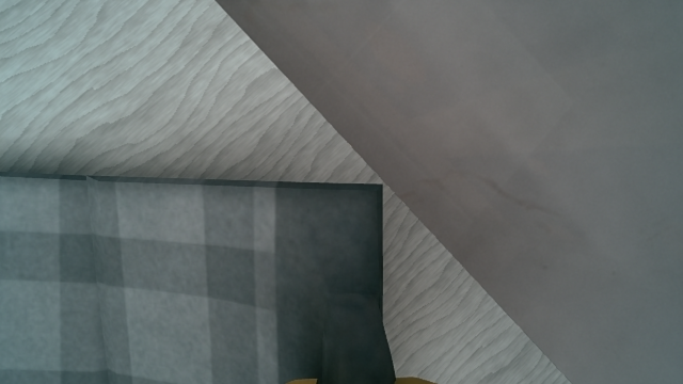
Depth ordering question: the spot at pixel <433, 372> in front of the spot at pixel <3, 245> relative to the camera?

no

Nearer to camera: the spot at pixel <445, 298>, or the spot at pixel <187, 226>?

the spot at pixel <187, 226>

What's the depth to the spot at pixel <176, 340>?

0.119 m

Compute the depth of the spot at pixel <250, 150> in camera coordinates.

0.151 m

